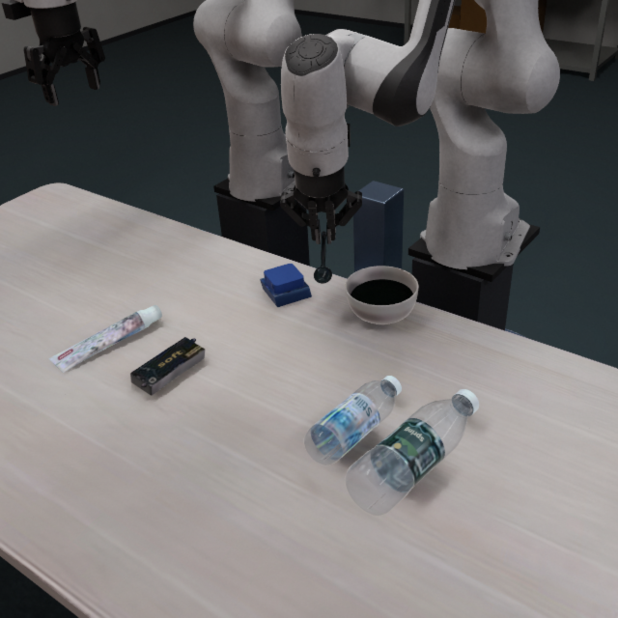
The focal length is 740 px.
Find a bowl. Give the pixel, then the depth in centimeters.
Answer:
(374,303), 119.1 centimeters

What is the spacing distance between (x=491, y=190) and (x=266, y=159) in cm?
50.3

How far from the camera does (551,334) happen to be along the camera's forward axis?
7.506 ft

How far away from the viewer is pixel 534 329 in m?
2.312

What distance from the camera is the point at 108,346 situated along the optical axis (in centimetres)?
117.7

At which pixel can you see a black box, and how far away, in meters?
(160,375), 1.088 meters

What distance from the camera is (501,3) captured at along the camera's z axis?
3.585 feet

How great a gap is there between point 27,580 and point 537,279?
181.8 centimetres

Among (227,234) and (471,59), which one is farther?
(227,234)

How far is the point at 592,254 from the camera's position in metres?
2.655

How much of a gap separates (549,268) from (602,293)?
20.7 cm

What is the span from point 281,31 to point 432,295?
559 mm

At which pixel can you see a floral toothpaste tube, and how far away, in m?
(84,350), 1.167 m

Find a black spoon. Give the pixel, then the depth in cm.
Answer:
(325, 273), 116.9 cm

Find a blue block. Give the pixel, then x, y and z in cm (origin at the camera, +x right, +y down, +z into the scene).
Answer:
(279, 285), at (-5.0, -4.0, 124.2)

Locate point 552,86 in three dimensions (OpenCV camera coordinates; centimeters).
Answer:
(36.5, -33.3, 110.4)

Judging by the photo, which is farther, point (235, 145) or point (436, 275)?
point (235, 145)

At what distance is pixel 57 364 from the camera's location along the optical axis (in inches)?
45.59

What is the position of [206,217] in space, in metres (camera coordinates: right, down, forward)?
(-0.423, -0.375, 3.033)

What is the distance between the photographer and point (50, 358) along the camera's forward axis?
1.173m

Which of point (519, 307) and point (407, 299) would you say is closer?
point (407, 299)

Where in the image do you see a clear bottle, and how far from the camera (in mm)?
(330, 443), 930 mm

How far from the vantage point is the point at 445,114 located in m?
1.201
